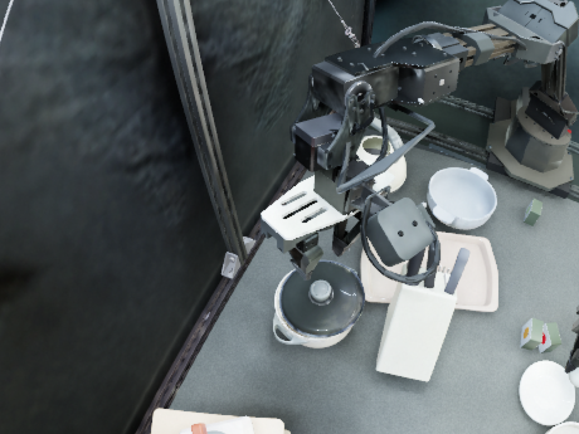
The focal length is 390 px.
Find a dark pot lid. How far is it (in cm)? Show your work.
Position in the image: (331, 308)
Opposite edges: (279, 299), (364, 299)
Size in the image = 364 − 279 = 85 px
Actual size ≈ 11.3 cm
Distance = focal length × actual size / size in the image = 390 × 11.3 / 85 = 51.8 cm
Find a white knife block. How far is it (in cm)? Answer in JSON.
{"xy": [409, 335], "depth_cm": 47.9}
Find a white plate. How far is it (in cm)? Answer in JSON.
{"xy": [545, 400], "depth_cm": 50.5}
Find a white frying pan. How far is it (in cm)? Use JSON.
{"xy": [573, 430], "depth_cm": 46.6}
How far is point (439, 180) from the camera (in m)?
0.691
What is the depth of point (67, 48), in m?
0.205
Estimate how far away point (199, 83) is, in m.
0.339
